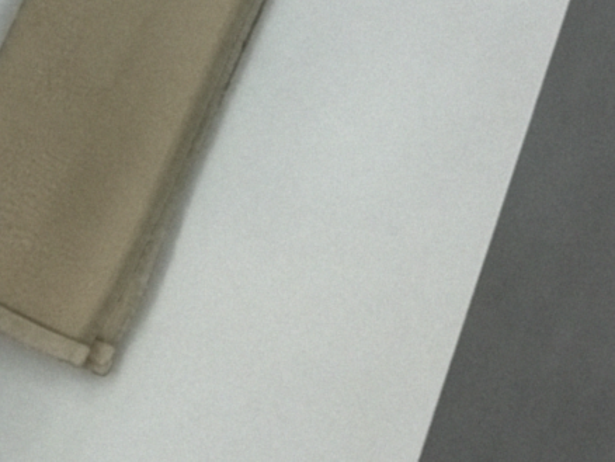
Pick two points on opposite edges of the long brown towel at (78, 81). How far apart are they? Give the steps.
Physical span ≈ 16.7 cm
Edge pixels: (0, 48), (206, 136)
Apparent span = √((206 − 0)² + (136 − 48)²) = 224 px
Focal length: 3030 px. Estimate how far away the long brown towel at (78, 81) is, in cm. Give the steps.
Depth = focal length × physical span ÷ apparent span = 3030 × 16.7 ÷ 224 = 225.9 cm
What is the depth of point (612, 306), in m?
3.066
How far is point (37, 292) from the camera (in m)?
2.226
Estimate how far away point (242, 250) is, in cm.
226.1
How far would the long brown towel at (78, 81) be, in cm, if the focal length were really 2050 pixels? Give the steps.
Depth = focal length × physical span ÷ apparent span = 2050 × 16.7 ÷ 224 = 152.8 cm
